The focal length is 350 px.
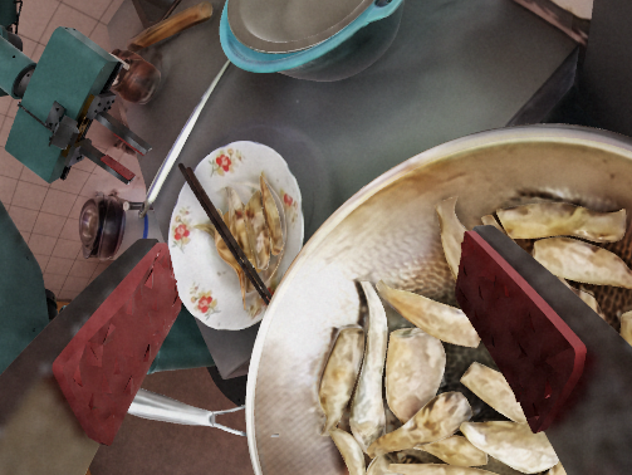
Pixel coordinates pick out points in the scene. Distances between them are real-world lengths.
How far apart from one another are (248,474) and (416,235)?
4.937 ft

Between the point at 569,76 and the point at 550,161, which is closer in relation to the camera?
the point at 550,161

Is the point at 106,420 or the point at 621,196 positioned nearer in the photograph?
the point at 106,420

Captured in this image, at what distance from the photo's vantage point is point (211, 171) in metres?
0.396

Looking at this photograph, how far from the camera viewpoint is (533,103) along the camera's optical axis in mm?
264

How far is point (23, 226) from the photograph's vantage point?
132.5cm

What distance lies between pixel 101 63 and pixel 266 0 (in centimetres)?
20.1

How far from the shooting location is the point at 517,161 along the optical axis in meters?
0.186

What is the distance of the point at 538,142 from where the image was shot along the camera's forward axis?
165mm

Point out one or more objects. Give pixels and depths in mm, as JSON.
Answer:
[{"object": "round container", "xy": [381, 25], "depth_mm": 266}, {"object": "food", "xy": [412, 382], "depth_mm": 251}]

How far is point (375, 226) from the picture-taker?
0.236 metres

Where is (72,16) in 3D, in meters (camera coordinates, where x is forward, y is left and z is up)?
(0.798, 0.798, 0.706)

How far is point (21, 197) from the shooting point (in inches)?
47.91

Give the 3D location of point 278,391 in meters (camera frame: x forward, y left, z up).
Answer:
(0.252, 0.028, -0.118)

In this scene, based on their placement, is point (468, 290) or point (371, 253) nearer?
point (468, 290)

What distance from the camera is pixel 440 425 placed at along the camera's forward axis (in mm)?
232

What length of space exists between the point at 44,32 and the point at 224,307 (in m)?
1.153

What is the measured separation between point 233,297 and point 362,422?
0.189 metres
